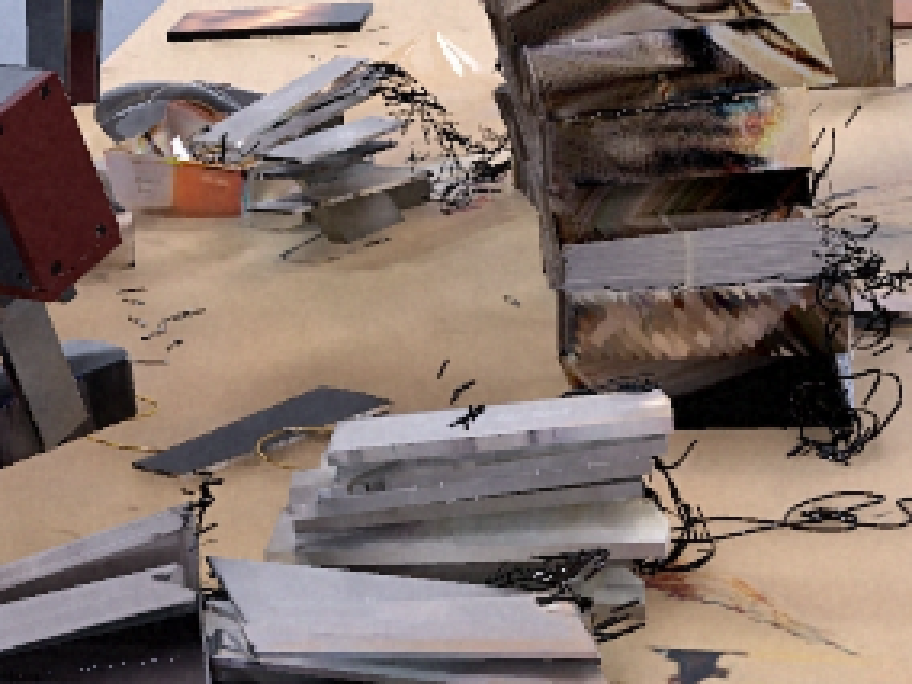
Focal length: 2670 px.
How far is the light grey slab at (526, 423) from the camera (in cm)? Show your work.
Actual size ≈ 13.3 cm
Edge pixels: (328, 444), (670, 409)
Size in pixels = sqrt((670 - 328)^2 + (444 - 409)^2) = 344 px
Depth = focal length * actual size / size in pixels = 2670 * 13.3 / 344 = 103.2 cm
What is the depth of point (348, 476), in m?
1.03
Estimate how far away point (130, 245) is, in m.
1.55
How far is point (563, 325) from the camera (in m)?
1.21
